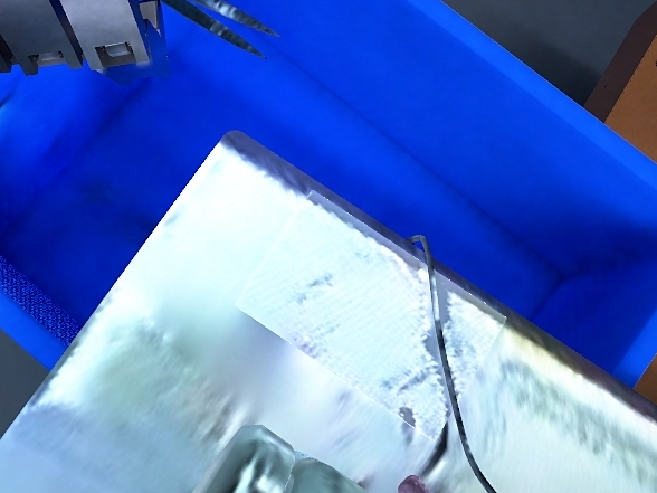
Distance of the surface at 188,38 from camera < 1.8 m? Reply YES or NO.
YES
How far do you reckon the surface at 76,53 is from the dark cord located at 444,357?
About 0.269 m
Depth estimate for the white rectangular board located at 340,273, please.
About 0.489 m
